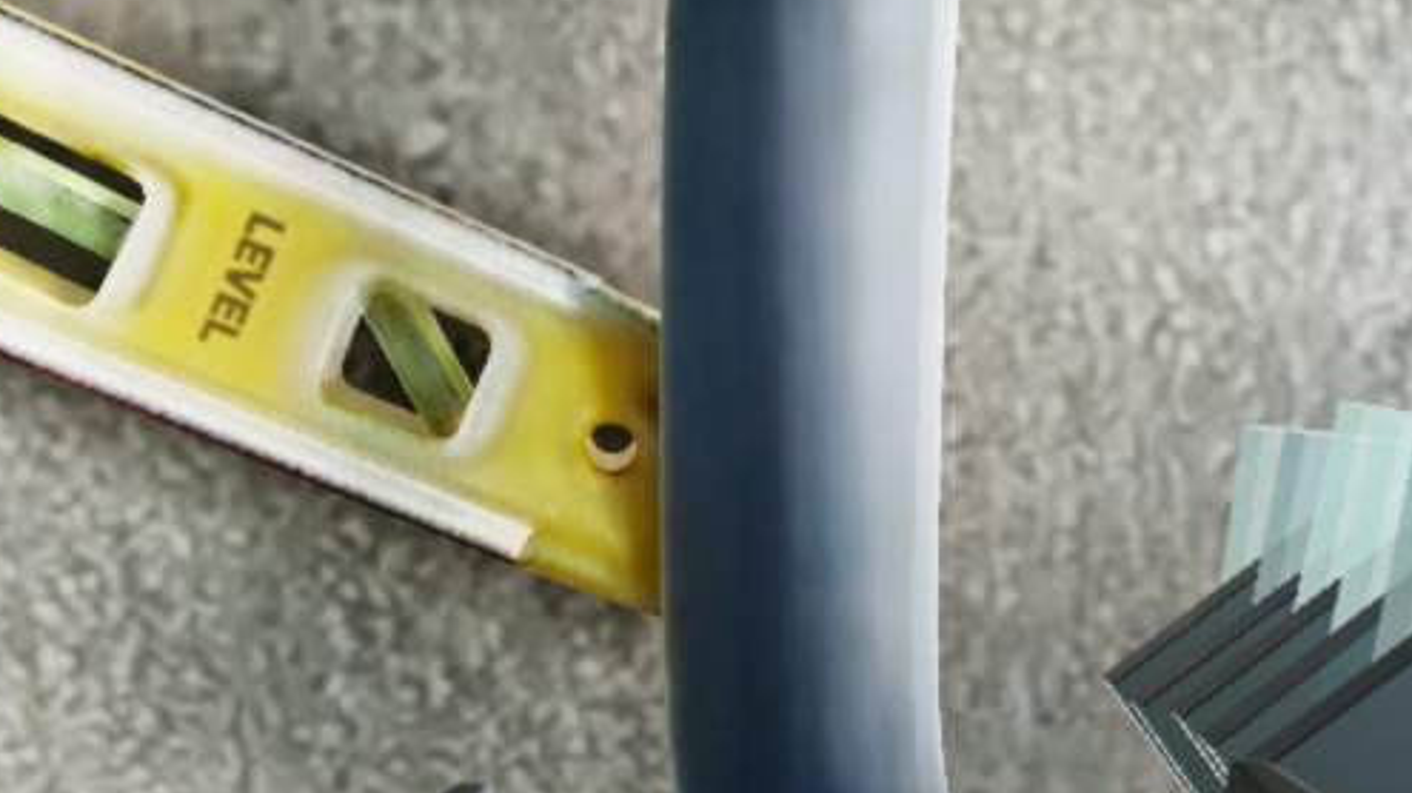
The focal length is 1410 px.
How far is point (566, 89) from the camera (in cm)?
21.7
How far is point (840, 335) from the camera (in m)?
0.175
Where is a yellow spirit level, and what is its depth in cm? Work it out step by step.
Location: (529, 480)
Edges: (216, 444), (344, 160)
Size in the image = sqrt((344 - 216)^2 + (444 - 160)^2) = 312 px
Physical size ≈ 4.5 cm
Distance from the camera = focal length * physical size / size in the image = 1410 * 4.5 / 312 = 20.3 cm
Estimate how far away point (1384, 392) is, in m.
0.241
